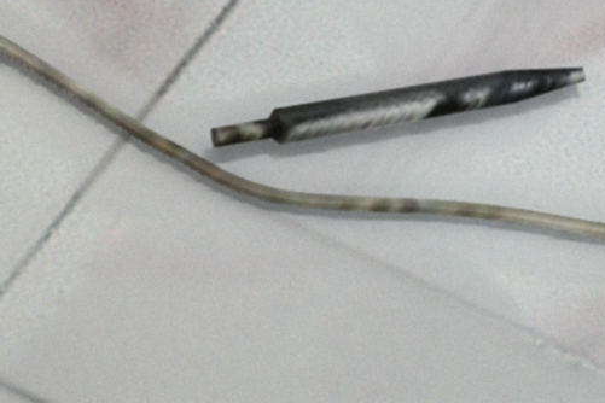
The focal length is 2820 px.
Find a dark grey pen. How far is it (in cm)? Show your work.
Location: (291, 128)
Edges: (211, 138), (584, 71)
Apparent span = √((584 - 211)² + (138 - 71)²) = 379 px
Physical span ≈ 15.5 cm
Depth = focal length × physical span / apparent span = 2820 × 15.5 / 379 = 115.3 cm
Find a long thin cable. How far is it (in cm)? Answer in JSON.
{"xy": [68, 82], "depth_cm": 112.1}
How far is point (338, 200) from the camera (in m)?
1.093
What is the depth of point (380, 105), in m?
1.115
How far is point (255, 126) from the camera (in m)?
1.106
